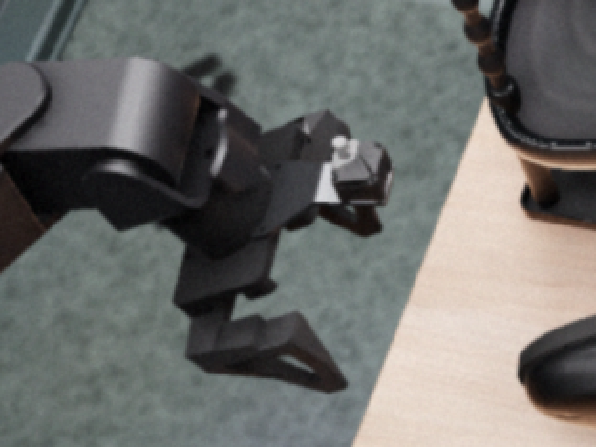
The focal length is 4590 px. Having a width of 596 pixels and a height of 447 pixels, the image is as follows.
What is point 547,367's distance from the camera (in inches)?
97.18

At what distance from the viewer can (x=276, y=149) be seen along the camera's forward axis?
2445mm

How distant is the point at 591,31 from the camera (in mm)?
2549

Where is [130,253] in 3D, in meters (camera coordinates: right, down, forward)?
(-0.130, 0.023, 3.576)

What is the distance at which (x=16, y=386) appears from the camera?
11.601 ft

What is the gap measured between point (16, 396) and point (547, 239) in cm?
97.6

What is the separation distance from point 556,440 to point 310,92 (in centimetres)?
108.9

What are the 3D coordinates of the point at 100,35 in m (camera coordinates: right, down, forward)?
(-0.159, -0.152, 3.702)

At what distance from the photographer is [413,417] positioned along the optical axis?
8.500 feet

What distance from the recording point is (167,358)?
351.2 centimetres

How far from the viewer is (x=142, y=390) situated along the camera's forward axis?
3502 mm

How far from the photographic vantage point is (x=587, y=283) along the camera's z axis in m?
2.608

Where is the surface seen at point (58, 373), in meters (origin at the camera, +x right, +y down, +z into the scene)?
(-0.184, 0.115, 3.532)

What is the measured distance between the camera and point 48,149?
7.776ft
